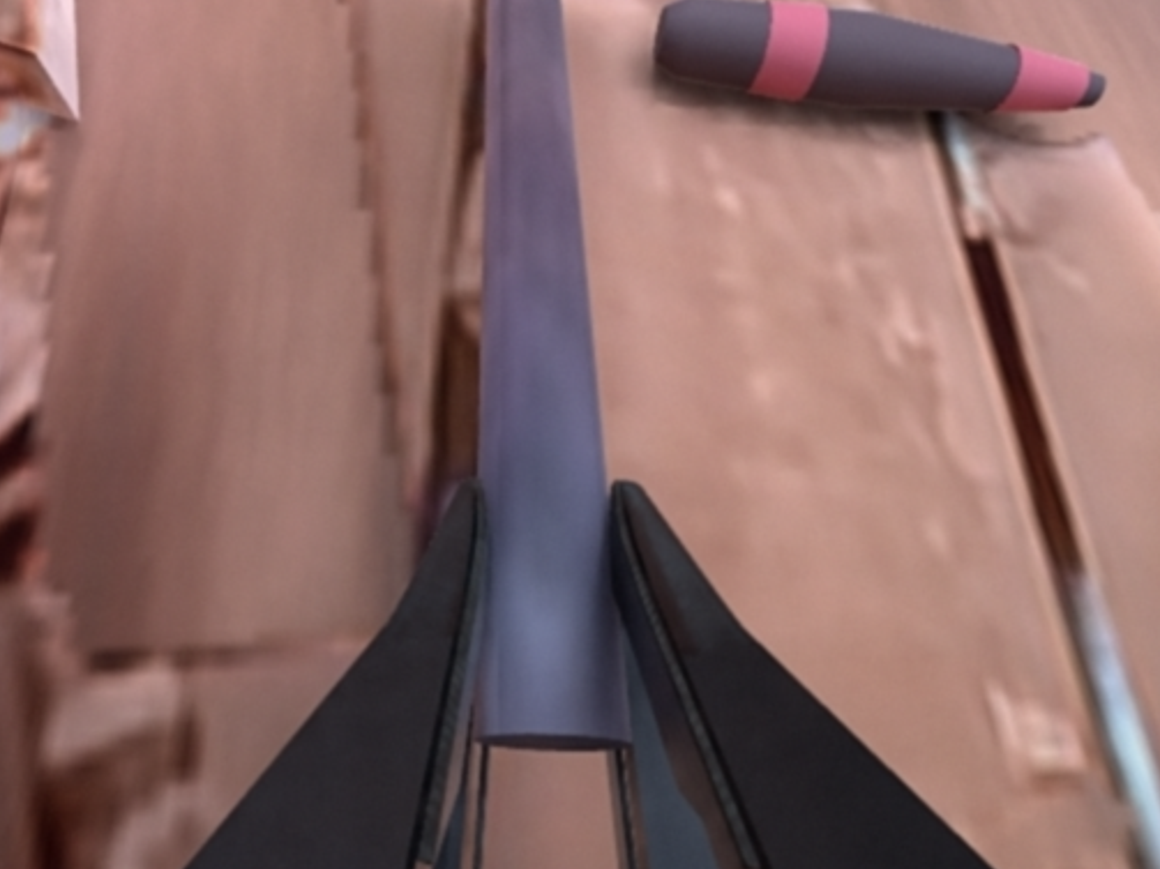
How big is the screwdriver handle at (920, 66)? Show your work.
Real size: about 13.9 cm
Edge pixels: (655, 33), (1104, 90)
Size in pixels = sqrt((1104 - 655)^2 + (90 - 33)^2) = 453 px
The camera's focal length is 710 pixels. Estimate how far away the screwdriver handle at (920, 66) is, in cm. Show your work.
Depth = focal length * real size / size in pixels = 710 * 13.9 / 453 = 21.8 cm
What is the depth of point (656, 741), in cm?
9.1
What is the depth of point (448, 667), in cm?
6.8
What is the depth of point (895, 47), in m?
0.208
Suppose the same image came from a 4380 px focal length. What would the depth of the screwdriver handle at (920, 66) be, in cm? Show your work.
Depth = focal length * real size / size in pixels = 4380 * 13.9 / 453 = 134.4 cm
